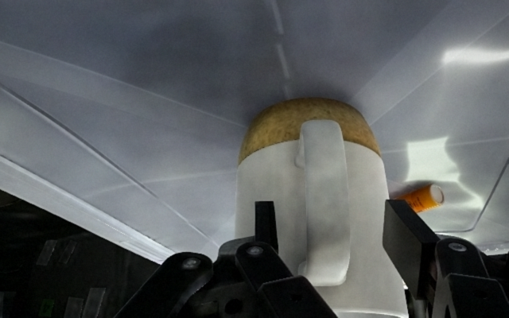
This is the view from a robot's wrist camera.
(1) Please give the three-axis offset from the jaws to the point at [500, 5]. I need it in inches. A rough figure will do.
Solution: 3 inches to the right / 3 inches up / 1 inch forward
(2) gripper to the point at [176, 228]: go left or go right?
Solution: left
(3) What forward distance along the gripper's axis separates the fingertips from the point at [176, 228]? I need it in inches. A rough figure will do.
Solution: 9 inches
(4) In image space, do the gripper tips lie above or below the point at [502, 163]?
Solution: below
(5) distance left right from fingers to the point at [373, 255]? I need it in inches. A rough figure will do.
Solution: 1 inch to the right
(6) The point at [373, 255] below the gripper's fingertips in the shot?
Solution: yes
